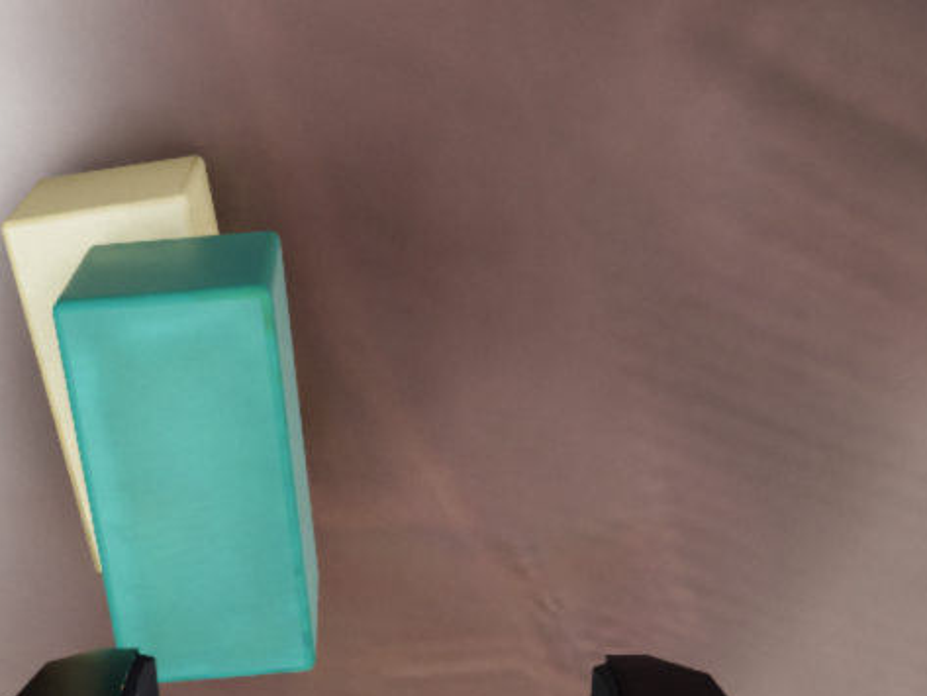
the green beam near 234,465 major axis length	0.065 m
range to the green beam near 234,465	0.190 m
true width of the green beam near 234,465	0.033 m
